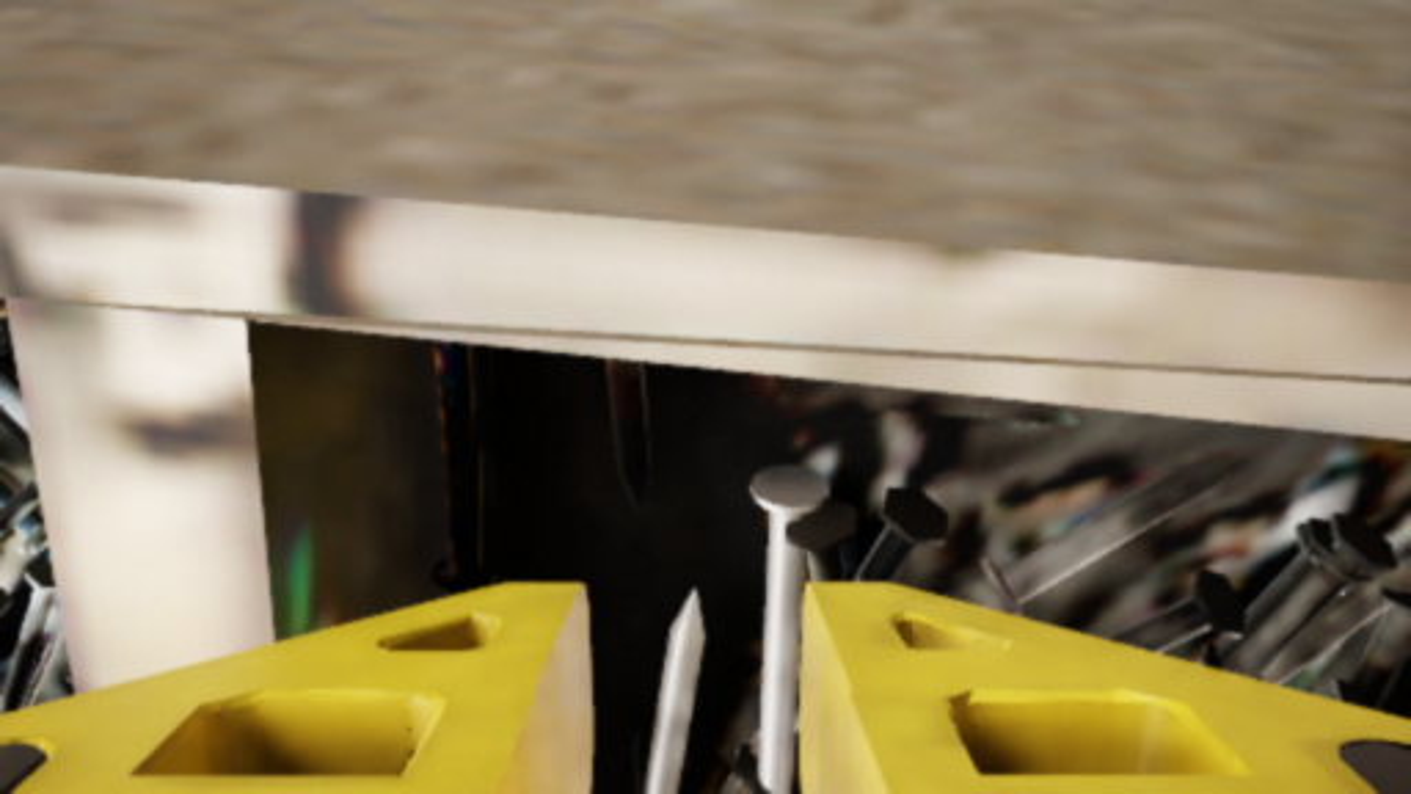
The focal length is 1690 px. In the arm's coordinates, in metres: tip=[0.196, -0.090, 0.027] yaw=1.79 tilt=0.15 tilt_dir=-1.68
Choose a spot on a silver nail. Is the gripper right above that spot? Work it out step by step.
Silver nail: at (778, 709)
Spot straight below the gripper: (732, 515)
Gap right in the picture: about 0.004 m
Gap up in the picture: about -0.014 m
Picture right, in the arm's axes = (cos(yaw), sin(yaw)) = (cos(1.79), sin(1.79)) = (-0.217, 0.976)
Picture up, in the arm's axes = (-sin(yaw), cos(yaw)) = (-0.976, -0.217)
Move = gap right * picture right + gap up * picture up = 0.004 * (-0.217, 0.976) + (-0.014) * (-0.976, -0.217) = (0.013, 0.007) m
New position = tip + move = (0.196, -0.090) + (0.013, 0.007) = (0.209, -0.083) m
Length of the move = sqrt(0.013^2 + 0.007^2) = 0.015 m
Lined up (within 0.02 m)? 0.015 < 0.02, so yes
